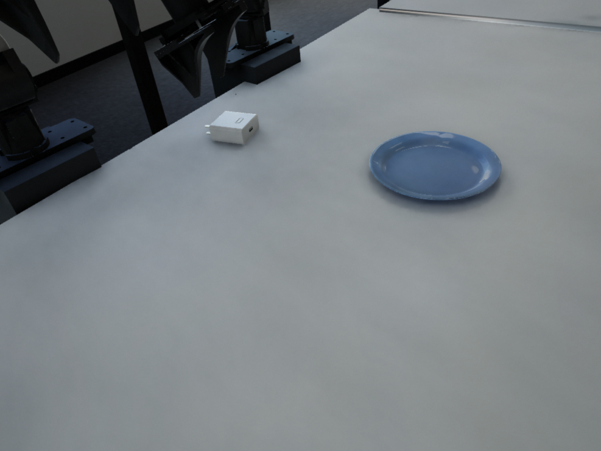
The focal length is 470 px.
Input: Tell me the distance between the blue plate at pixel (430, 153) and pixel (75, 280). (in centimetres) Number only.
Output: 50.2
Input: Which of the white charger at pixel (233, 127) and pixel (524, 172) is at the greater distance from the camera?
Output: white charger at pixel (233, 127)
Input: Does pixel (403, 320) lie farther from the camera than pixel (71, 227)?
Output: no
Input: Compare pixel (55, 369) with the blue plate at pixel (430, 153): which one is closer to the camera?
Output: pixel (55, 369)
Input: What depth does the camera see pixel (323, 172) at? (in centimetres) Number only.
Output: 68.4
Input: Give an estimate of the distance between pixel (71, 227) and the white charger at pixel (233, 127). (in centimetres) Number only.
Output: 28.2
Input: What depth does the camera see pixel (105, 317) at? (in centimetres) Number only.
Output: 50.1
